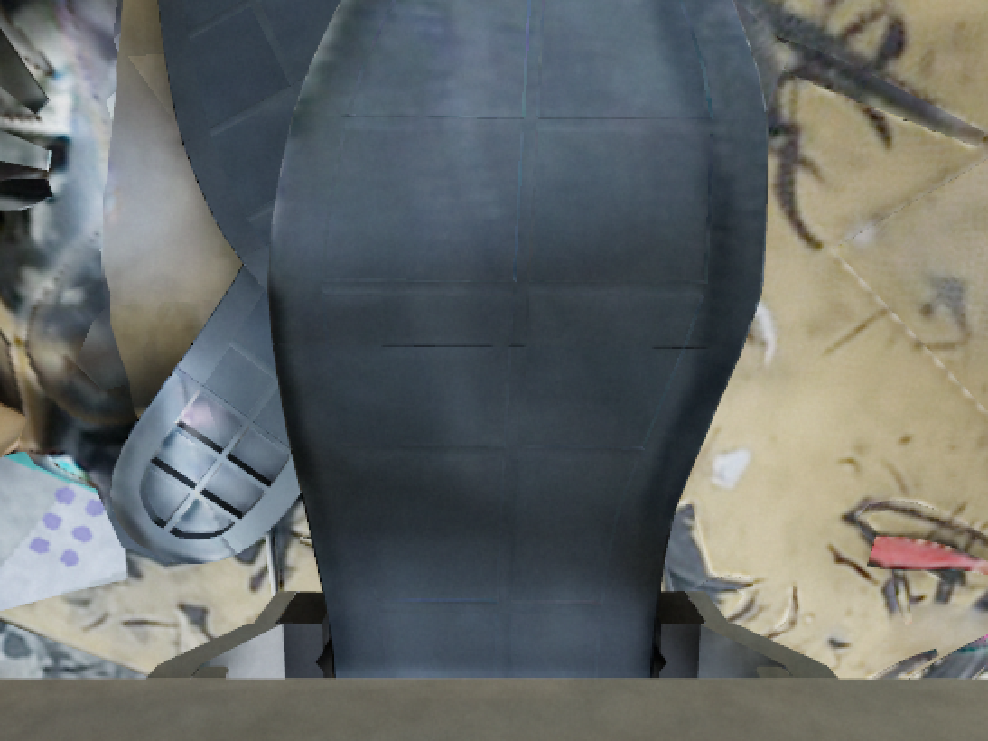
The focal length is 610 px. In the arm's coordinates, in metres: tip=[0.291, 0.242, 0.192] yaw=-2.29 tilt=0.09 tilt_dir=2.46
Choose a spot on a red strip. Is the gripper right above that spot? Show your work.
Red strip: at (902, 557)
Spot straight below the gripper: (488, 459)
Error right in the image: about 0.189 m
Error up in the image: about -0.052 m
Image right, in the arm's axes = (cos(yaw), sin(yaw)) = (cos(-2.29), sin(-2.29)) = (-0.659, -0.752)
Image up, in the arm's axes = (-sin(yaw), cos(yaw)) = (0.752, -0.659)
Move = error right * image right + error up * image up = 0.189 * (-0.659, -0.752) + (-0.052) * (0.752, -0.659) = (-0.164, -0.108) m
Target = tip + move = (0.291, 0.242) + (-0.164, -0.108) = (0.127, 0.134) m
Length of the move = sqrt((-0.164)^2 + (-0.108)^2) = 0.196 m
Lined up (within 0.02 m)? 0.196 >= 0.02, so no
